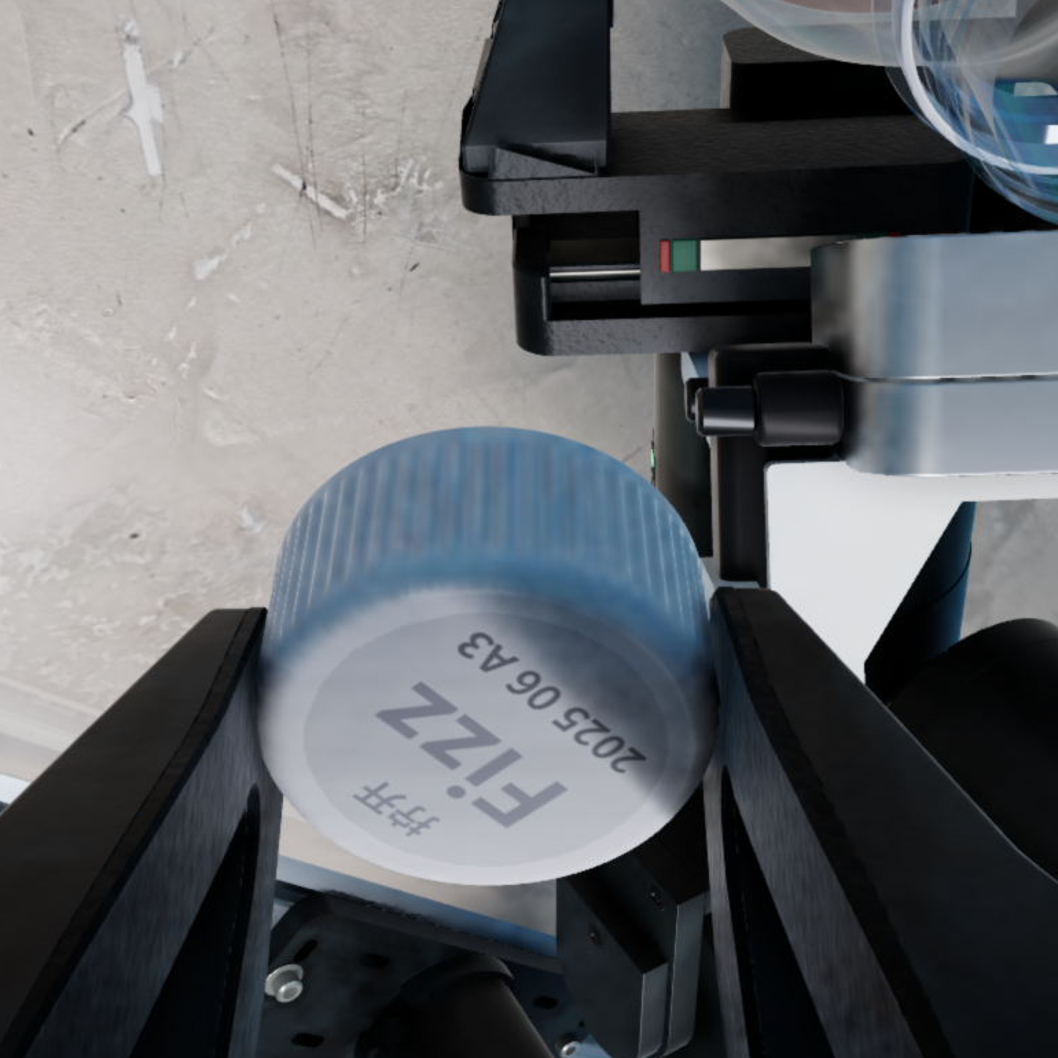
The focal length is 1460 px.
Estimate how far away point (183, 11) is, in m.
0.33
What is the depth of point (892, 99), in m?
0.24
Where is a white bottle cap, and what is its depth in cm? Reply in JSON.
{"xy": [455, 680], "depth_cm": 9.0}
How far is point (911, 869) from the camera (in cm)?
6.3
